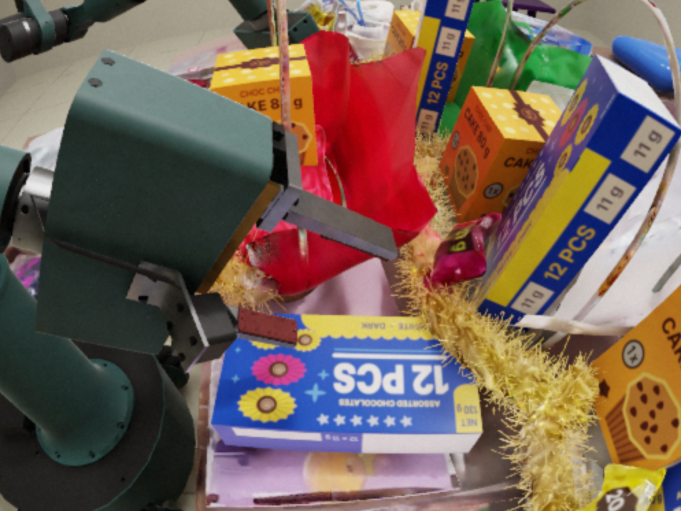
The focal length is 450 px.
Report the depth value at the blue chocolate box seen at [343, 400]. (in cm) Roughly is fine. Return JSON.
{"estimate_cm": 29}
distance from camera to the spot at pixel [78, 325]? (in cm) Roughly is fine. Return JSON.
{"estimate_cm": 20}
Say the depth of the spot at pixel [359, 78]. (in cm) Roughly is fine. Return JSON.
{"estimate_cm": 41}
